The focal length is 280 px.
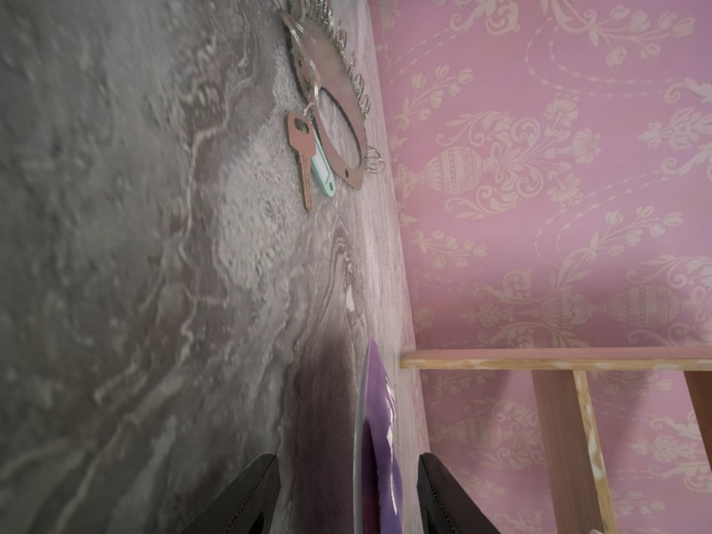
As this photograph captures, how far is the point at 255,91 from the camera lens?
0.127 meters

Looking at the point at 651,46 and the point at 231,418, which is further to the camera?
the point at 651,46

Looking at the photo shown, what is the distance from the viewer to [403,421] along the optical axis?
362mm

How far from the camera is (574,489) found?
1.134 feet

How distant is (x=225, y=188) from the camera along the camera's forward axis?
103 millimetres

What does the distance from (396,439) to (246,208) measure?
313mm

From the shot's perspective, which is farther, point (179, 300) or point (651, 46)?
point (651, 46)

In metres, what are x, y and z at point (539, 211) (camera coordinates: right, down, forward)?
(0.312, -0.094, 0.469)

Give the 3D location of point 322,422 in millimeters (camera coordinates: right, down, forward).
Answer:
(-18, 87, 155)

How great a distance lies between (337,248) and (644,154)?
0.518m

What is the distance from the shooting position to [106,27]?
0.070m

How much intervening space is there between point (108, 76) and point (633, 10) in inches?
24.75

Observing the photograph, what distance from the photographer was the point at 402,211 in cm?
53.5

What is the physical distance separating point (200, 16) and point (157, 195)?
0.241ft

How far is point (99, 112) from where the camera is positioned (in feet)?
0.220

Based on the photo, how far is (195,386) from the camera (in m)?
0.083

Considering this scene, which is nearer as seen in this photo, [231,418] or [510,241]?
[231,418]
